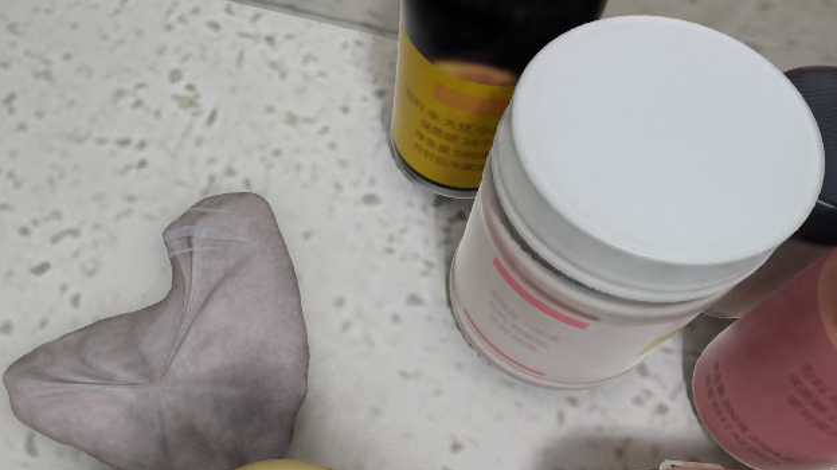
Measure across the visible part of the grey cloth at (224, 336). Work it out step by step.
Actual size ≈ 11.3 cm
Endpoints: (97, 459), (294, 271)
Apparent size = √((294 − 97)² + (459 − 271)²) = 272 px
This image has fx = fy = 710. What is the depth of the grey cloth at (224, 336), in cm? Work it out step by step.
Depth = focal length × actual size ÷ apparent size = 710 × 11.3 ÷ 272 = 29.5 cm
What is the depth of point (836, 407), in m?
0.22
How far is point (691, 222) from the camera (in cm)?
19.5
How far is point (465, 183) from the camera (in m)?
0.32
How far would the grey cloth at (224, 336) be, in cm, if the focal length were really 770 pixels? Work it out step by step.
Depth = focal length × actual size ÷ apparent size = 770 × 11.3 ÷ 272 = 32.0 cm
